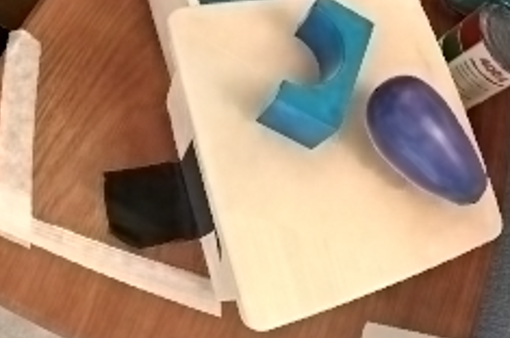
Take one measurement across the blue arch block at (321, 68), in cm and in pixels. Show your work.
Physical span ~ 6.5 cm
Opposite edges: (290, 139), (348, 8)
Apparent span = sqrt((348 - 290)**2 + (139 - 8)**2) = 143 px
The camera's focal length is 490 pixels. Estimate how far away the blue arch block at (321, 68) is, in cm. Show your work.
Depth = focal length * physical span / apparent span = 490 * 6.5 / 143 = 22.3 cm
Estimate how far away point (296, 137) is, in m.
0.214
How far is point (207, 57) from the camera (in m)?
0.221
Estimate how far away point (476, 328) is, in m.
0.333
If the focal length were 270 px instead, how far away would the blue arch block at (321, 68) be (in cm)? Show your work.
Depth = focal length * physical span / apparent span = 270 * 6.5 / 143 = 12.3 cm
